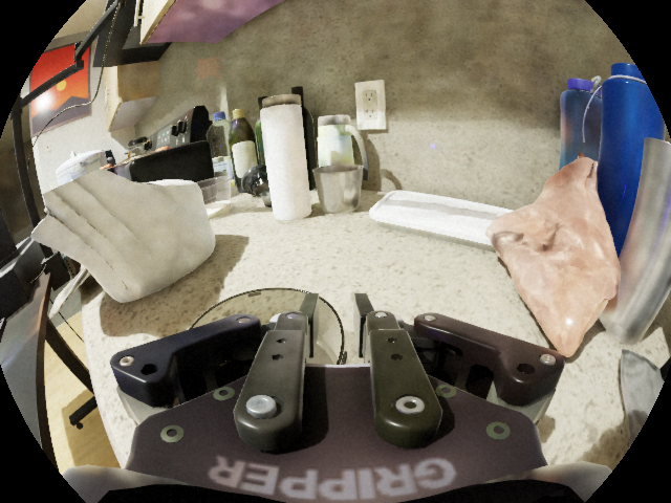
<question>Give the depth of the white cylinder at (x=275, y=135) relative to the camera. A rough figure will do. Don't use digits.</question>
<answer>thirty-six centimetres</answer>
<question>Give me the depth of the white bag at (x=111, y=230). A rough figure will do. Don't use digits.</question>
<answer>eighteen centimetres</answer>
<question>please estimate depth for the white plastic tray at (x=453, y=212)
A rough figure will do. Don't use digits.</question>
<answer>thirty-six centimetres</answer>
